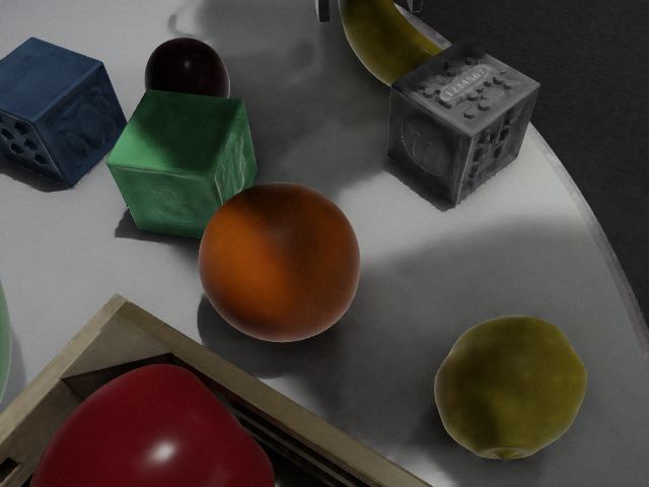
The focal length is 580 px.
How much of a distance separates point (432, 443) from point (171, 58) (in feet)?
0.809

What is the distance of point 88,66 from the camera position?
32.5 cm

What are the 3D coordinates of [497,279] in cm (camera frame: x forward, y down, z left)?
(29.4, 1.8, -8.7)

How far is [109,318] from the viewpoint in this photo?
22.9 cm

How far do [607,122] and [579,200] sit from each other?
1.759 metres

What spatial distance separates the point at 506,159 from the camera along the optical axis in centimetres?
33.5

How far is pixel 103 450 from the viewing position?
176 mm

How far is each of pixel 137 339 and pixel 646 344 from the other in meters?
0.226

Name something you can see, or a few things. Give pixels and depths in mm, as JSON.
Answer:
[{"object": "orange fruit", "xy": [296, 282], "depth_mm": 228}, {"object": "grey patterned block", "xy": [435, 128], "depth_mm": 296}, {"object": "yellow fruit", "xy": [491, 375], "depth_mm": 210}, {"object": "green block", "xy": [162, 166], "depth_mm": 274}]

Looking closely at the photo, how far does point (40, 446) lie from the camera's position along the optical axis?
22.2 centimetres

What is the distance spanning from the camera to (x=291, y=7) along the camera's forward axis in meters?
0.441

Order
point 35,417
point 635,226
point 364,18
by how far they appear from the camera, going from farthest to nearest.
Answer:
point 635,226
point 364,18
point 35,417

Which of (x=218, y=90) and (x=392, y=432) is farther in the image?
(x=218, y=90)

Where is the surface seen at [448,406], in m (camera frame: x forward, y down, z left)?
(0.220, 0.062, -0.047)

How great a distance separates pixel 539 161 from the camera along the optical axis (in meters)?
0.339

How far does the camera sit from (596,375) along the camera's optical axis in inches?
10.33

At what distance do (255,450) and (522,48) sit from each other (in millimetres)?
2188

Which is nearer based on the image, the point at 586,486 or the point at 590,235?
the point at 586,486
